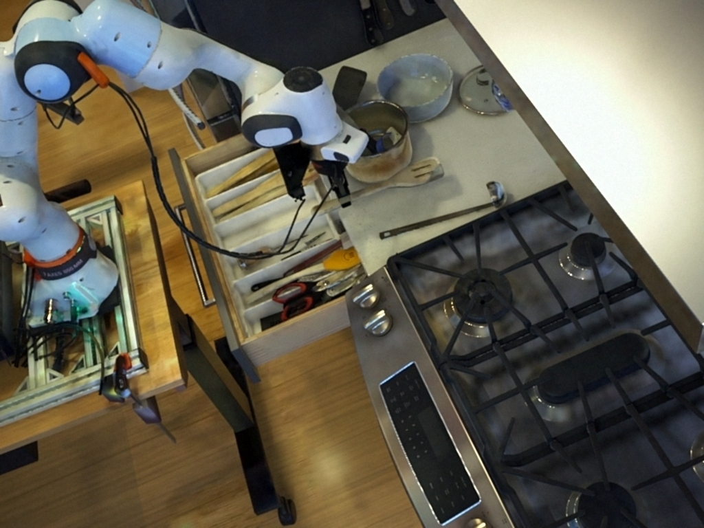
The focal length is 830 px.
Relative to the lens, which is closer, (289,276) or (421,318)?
(421,318)

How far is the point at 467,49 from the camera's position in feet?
6.759

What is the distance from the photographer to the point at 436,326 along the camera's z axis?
5.397 ft

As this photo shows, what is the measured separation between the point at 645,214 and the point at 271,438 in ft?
6.753

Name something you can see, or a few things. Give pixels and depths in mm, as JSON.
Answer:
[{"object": "yellow spatula", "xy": [352, 258], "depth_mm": 1889}, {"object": "stove grates", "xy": [633, 276], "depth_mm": 1544}, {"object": "drawer", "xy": [226, 306], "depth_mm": 1826}, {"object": "stove grate", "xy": [448, 365], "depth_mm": 1517}, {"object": "grey bowl", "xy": [410, 78], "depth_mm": 2028}, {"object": "wooden slotted spoon", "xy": [411, 176], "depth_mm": 1754}]

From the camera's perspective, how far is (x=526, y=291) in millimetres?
1659

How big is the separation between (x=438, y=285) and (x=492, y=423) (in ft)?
1.069

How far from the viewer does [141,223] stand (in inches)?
77.97

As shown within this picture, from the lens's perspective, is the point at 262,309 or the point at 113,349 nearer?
the point at 113,349

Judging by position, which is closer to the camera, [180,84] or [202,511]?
[202,511]

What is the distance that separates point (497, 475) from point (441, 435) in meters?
0.130

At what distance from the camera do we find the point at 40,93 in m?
1.318

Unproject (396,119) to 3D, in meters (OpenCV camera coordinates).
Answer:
(0.101, -0.328, 1.886)

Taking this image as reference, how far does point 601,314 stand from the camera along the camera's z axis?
5.227 feet

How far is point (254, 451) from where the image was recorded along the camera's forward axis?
2378 millimetres

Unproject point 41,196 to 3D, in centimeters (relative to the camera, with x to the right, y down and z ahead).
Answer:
(-58.3, -12.6, 155.3)

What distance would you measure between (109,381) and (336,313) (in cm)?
49.5

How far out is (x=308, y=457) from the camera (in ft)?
8.238
